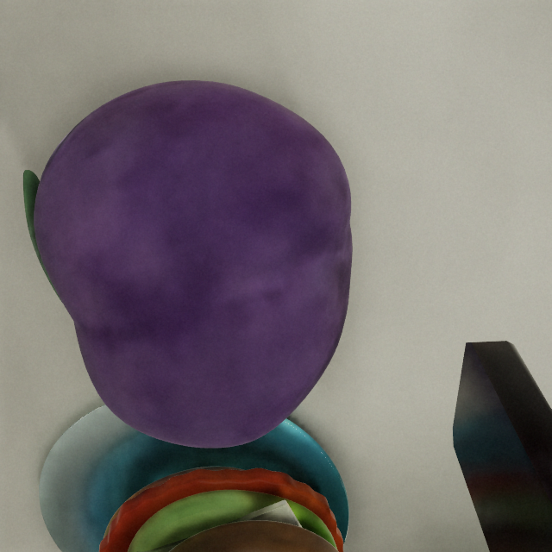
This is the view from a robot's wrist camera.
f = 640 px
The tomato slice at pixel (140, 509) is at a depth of 0.19 metres.
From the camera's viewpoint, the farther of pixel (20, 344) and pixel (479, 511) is pixel (20, 344).
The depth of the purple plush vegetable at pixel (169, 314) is 0.12 metres.
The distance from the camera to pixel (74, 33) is 0.16 metres.
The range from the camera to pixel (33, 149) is 0.17 metres.
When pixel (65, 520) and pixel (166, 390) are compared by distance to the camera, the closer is pixel (166, 390).
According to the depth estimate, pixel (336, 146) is 0.17 metres from the camera.
